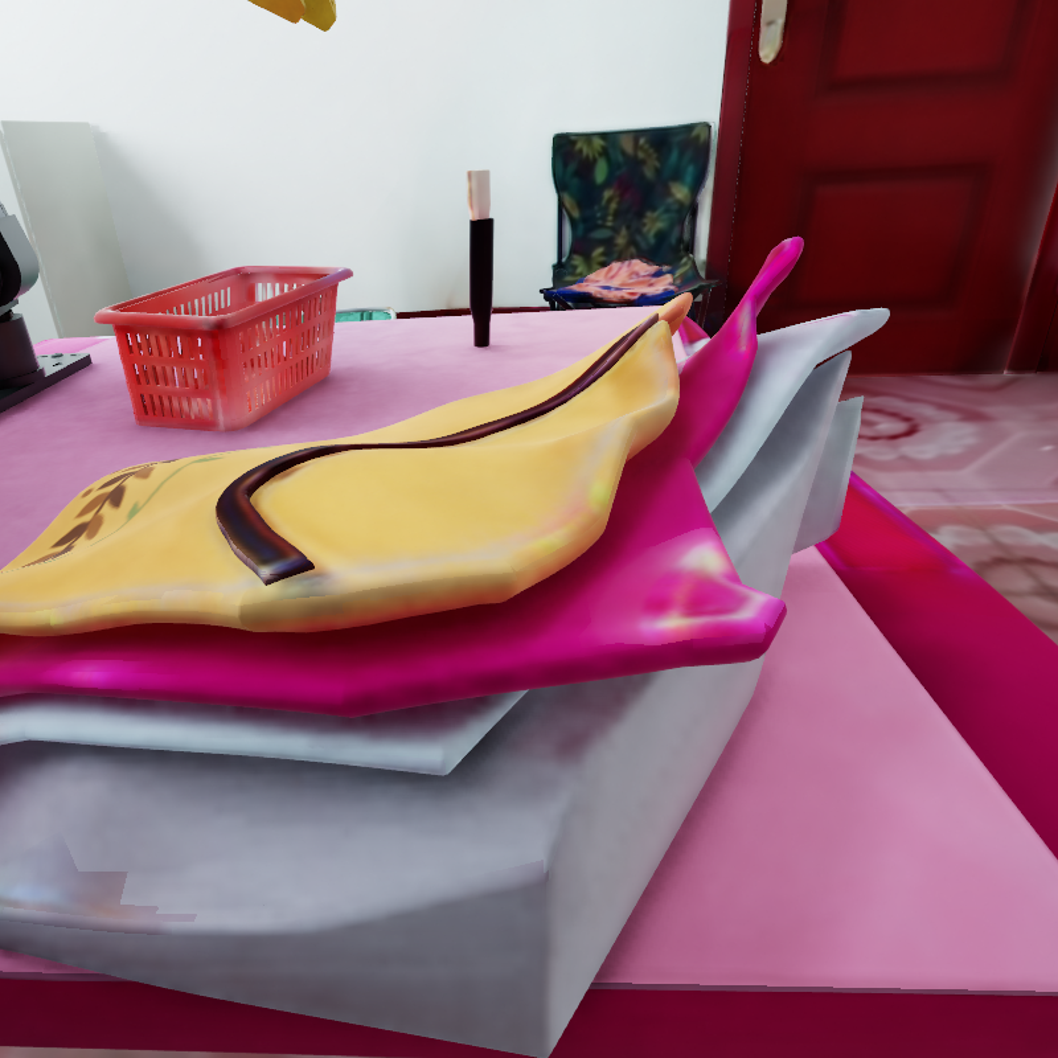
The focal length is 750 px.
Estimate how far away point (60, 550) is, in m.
0.259
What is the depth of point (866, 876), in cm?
21.4
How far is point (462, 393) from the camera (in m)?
0.638
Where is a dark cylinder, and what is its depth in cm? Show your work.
Location: (476, 184)
Opposite edges: (478, 169), (484, 347)
Size in pixels = sqrt((484 - 478)^2 + (347 - 169)^2) = 178 px
Physical size: about 16.3 cm
Depth = focal length * physical size / size in pixels = 750 * 16.3 / 178 = 68.7 cm
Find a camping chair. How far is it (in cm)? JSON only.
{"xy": [619, 183], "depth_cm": 209.6}
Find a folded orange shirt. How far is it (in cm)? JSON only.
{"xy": [347, 548], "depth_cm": 15.0}
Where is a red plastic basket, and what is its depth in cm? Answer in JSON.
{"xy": [226, 401], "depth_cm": 57.2}
